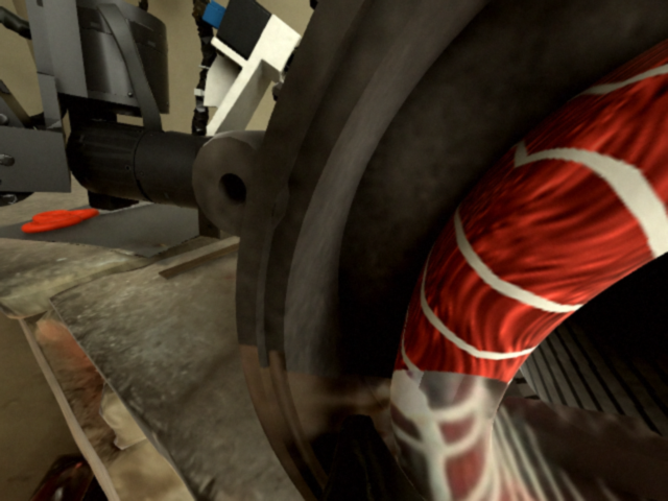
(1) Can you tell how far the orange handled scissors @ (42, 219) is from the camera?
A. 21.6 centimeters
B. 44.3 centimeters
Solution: B. 44.3 centimeters
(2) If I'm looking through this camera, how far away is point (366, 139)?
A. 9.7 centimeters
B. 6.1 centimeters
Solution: B. 6.1 centimeters
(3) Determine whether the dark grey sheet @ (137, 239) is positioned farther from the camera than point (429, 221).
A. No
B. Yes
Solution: B. Yes
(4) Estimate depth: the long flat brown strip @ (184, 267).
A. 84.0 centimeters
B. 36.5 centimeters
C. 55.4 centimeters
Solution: B. 36.5 centimeters
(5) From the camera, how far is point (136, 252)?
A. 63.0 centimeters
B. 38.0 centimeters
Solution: B. 38.0 centimeters
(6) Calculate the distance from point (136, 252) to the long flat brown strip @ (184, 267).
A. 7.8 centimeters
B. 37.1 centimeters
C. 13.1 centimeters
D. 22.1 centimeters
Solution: A. 7.8 centimeters
